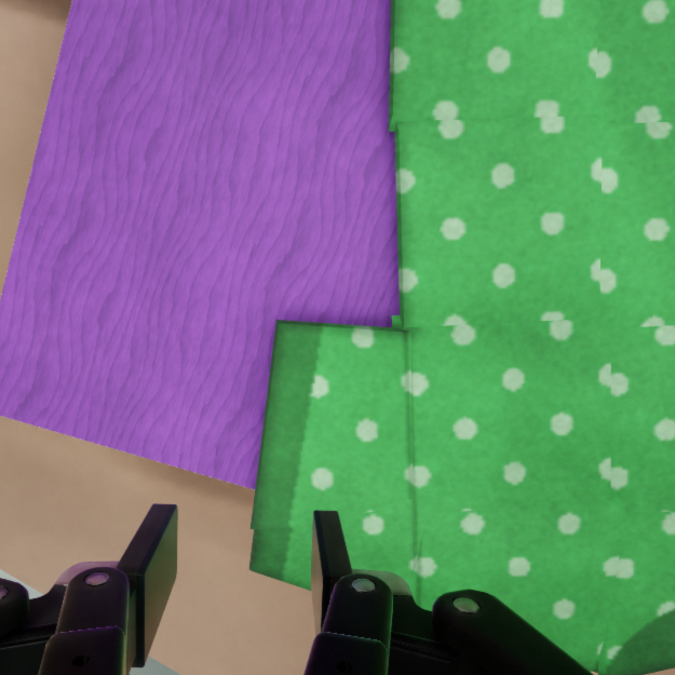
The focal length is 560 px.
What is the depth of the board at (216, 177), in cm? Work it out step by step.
True size: about 13.7 cm
Edge pixels: (40, 135), (397, 220)
Size in the image = sqrt((397 - 40)^2 + (220 - 135)^2) = 367 px
Depth = focal length * true size / size in the image = 560 * 13.7 / 367 = 20.9 cm
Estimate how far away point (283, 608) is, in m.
0.320
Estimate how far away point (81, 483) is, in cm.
31.6
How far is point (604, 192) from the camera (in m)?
0.204
